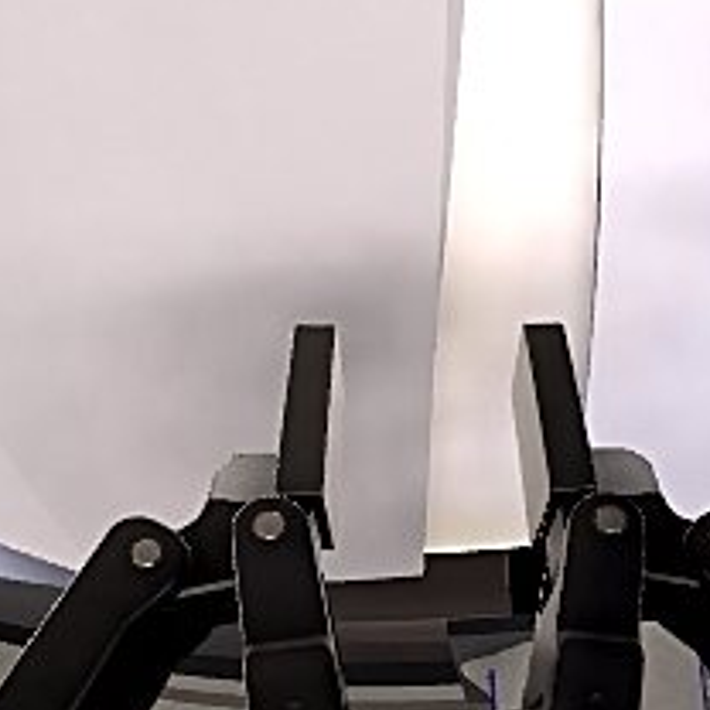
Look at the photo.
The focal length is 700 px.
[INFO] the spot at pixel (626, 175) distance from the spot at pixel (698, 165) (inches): 0.8
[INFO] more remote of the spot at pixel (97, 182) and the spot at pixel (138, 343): spot at pixel (138, 343)
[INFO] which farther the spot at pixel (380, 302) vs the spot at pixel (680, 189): spot at pixel (380, 302)
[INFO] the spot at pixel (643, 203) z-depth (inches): 6.6
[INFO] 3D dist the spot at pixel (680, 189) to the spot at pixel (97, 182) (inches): 5.9
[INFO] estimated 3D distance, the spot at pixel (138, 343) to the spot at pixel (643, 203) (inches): 6.0
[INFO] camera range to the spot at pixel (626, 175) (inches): 6.4
